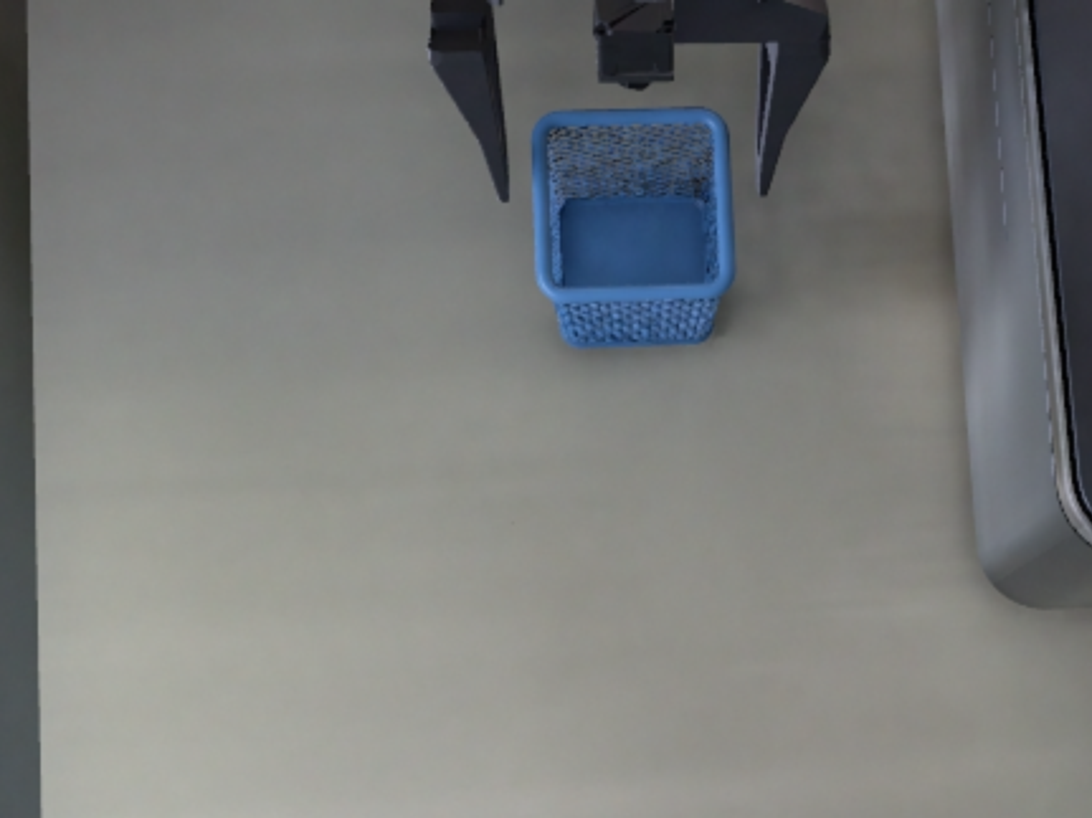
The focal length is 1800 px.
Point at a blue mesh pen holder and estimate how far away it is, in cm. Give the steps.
Position in the image: (609, 300)
Edge pixels: (535, 230), (734, 223)
Size in the image = √((734 - 535)² + (230 - 223)²) = 199 px
Actual size ≈ 7.8 cm
Distance = focal length · actual size / size in the image = 1800 · 7.8 / 199 = 70.6 cm
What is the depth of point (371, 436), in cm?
79.0
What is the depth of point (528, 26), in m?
0.820
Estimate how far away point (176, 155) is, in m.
0.801
